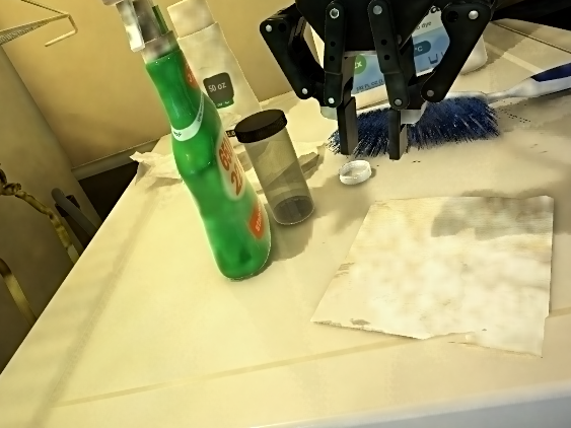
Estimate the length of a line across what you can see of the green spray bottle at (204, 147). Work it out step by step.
Physical size ≈ 19.7 cm
Edges: (167, 55), (254, 271)
Size in the image = sqrt((254 - 167)^2 + (271 - 55)^2) = 233 px
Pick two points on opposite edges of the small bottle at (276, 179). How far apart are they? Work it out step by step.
Physical size ≈ 4.2 cm
Edges: (261, 186), (302, 170)
Size in the image = sqrt((302 - 261)^2 + (186 - 170)^2) = 44 px
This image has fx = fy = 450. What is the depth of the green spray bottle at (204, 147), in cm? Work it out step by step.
Depth = focal length * physical size / size in the image = 450 * 19.7 / 233 = 38.0 cm
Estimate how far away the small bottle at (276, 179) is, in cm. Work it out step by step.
Depth = focal length * physical size / size in the image = 450 * 4.2 / 44 = 43.0 cm
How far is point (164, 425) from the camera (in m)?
0.290
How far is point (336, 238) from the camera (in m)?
0.399
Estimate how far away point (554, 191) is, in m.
0.346
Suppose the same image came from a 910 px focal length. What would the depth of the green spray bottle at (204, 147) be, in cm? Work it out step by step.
Depth = focal length * physical size / size in the image = 910 * 19.7 / 233 = 76.9 cm
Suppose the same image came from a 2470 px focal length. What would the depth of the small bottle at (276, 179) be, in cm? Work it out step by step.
Depth = focal length * physical size / size in the image = 2470 * 4.2 / 44 = 235.8 cm
